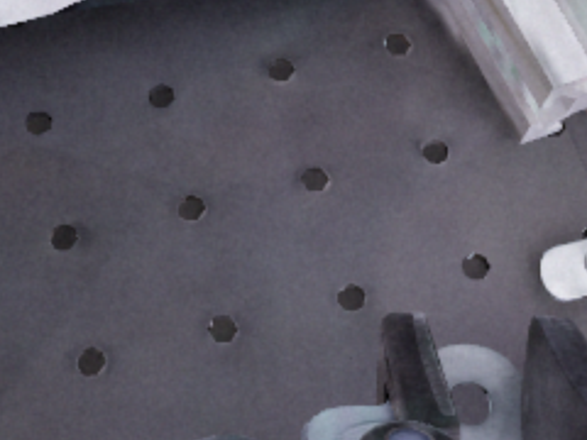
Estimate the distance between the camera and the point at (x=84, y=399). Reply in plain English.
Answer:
The depth is 20.4 cm.
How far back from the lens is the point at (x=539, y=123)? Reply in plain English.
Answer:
Its depth is about 22.2 cm.
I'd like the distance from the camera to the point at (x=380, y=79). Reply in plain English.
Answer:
The camera is 23.3 cm from the point at (x=380, y=79).
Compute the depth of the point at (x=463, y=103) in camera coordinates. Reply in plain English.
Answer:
The camera is 23.2 cm from the point at (x=463, y=103).
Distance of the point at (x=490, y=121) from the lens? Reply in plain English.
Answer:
The depth is 23.1 cm.
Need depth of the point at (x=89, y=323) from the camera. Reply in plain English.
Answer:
Somewhere near 21.0 cm.
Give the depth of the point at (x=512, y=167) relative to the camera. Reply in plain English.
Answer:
22.7 cm from the camera.
